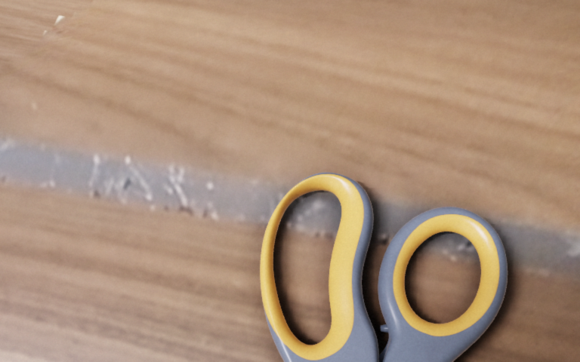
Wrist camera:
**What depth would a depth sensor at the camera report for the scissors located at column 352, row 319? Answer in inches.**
7.4 in

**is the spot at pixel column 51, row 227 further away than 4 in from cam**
yes

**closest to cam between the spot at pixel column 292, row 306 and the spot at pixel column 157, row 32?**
the spot at pixel column 292, row 306

